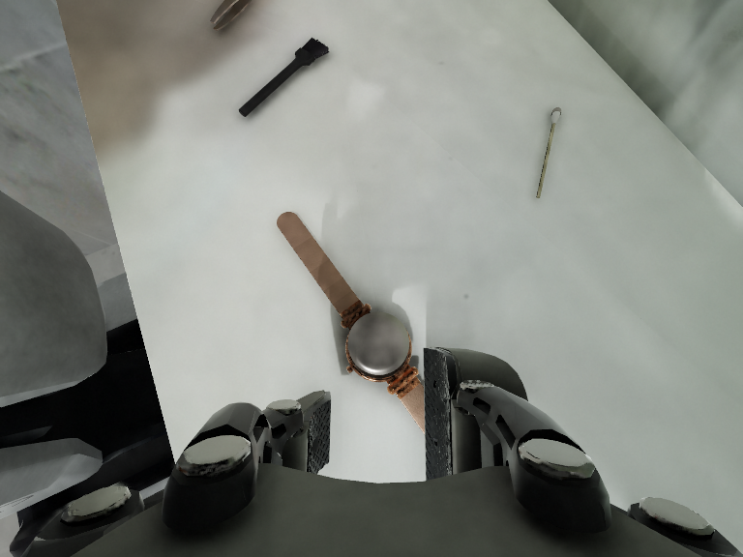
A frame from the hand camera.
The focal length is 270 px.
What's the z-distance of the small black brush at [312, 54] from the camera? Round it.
0.19m
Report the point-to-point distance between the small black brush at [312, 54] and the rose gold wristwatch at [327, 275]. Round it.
0.16m
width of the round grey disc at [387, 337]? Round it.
0.03m
